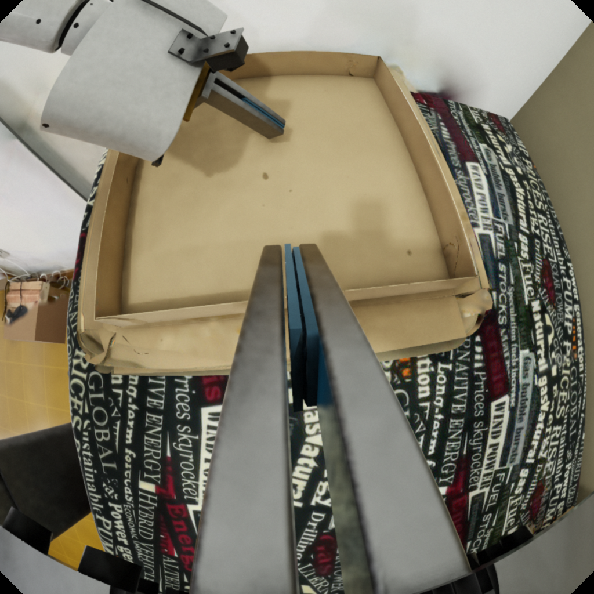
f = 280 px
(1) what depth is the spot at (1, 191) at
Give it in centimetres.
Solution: 41.0 centimetres
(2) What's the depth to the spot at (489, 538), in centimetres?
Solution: 21.2 centimetres
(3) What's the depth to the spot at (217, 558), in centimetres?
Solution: 1.4 centimetres
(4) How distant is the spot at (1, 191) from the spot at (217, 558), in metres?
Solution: 0.949 metres
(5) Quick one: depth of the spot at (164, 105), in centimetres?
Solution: 12.9 centimetres
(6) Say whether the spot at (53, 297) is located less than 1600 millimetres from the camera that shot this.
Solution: yes
